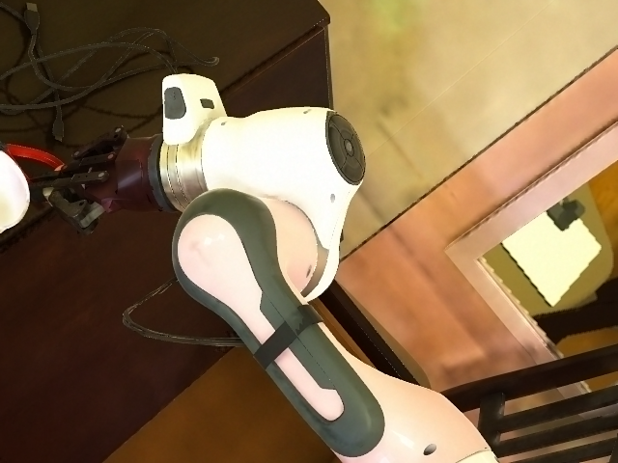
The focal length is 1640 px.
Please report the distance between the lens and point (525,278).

Point (525,278) sits about 8.6 ft away.

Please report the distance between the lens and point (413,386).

Point (413,386) sits about 4.6 ft away.

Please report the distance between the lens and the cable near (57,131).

The cable near (57,131) sits about 5.7 ft away.

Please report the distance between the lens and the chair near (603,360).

The chair near (603,360) sits about 8.2 ft away.

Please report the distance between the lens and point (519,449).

Point (519,449) sits about 8.3 ft away.

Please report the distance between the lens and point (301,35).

Point (301,35) sits about 6.6 ft away.

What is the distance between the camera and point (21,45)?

5.8 ft or so.

